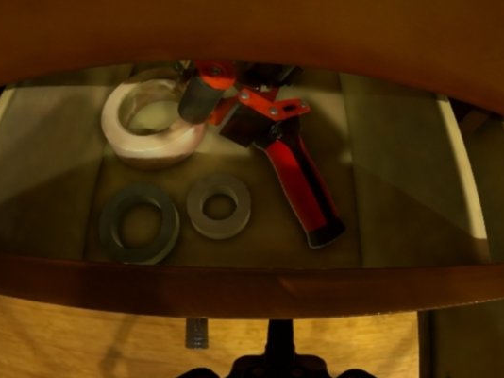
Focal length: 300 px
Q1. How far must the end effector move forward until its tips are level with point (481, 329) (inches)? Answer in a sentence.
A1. The fingertips would draw level with point (481, 329) after a forward move of 1.6 in.

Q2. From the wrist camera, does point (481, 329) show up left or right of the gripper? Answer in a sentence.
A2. With the gripper as reference, point (481, 329) sits to the right.

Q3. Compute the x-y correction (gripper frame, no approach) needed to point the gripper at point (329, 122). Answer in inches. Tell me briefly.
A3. Shift 2.0 in right and 4.8 in up.

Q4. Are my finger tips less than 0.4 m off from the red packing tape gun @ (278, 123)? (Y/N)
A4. Y

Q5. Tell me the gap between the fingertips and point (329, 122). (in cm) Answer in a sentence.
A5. The gap between the jaw tips and point (329, 122) is about 26.2 cm.

